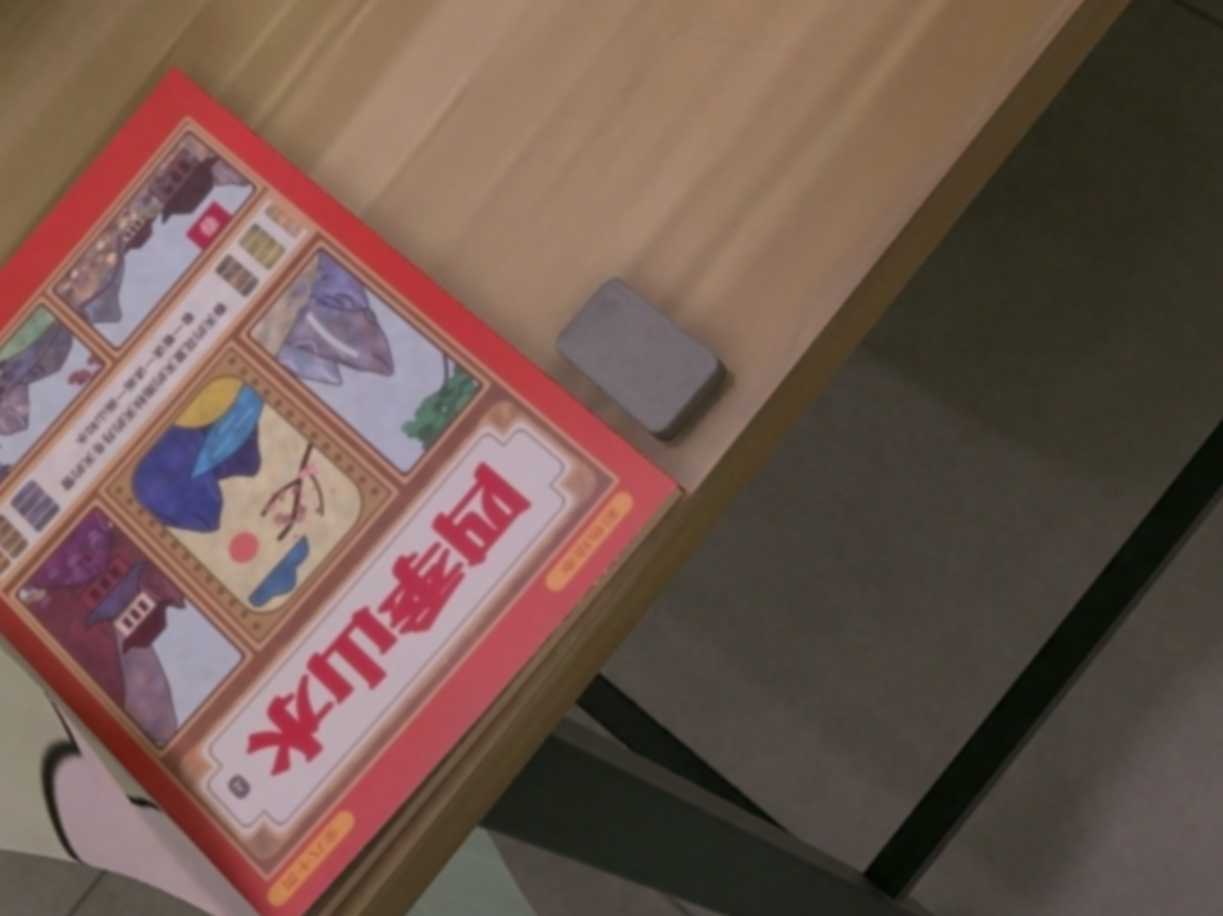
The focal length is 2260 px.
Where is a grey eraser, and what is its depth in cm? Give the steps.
Pixel: (622, 355)
Edge pixels: (608, 395), (673, 320)
Size in pixels = sqrt((673 - 608)^2 + (395 - 320)^2) = 99 px
Physical size ≈ 2.5 cm
Depth = focal length * physical size / size in pixels = 2260 * 2.5 / 99 = 57.1 cm
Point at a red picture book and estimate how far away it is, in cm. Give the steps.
Pixel: (276, 513)
Edge pixels: (66, 704), (425, 275)
Size in pixels = sqrt((425 - 66)^2 + (704 - 275)^2) = 559 px
Physical size ≈ 14.7 cm
Depth = focal length * physical size / size in pixels = 2260 * 14.7 / 559 = 59.4 cm
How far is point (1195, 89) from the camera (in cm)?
132.6
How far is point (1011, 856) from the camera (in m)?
1.238
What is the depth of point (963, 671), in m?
1.276
